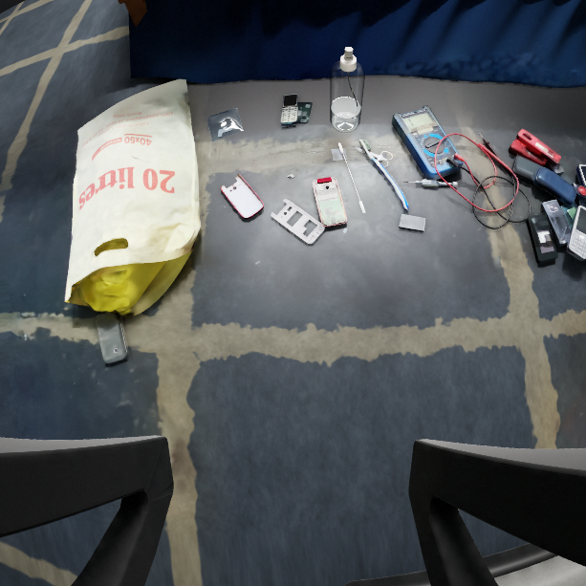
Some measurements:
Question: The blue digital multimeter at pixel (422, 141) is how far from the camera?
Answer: 741 millimetres

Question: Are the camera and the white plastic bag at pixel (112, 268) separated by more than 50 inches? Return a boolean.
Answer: False

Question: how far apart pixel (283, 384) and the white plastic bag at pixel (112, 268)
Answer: 392 millimetres

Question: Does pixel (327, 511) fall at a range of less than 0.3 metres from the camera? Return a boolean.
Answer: False

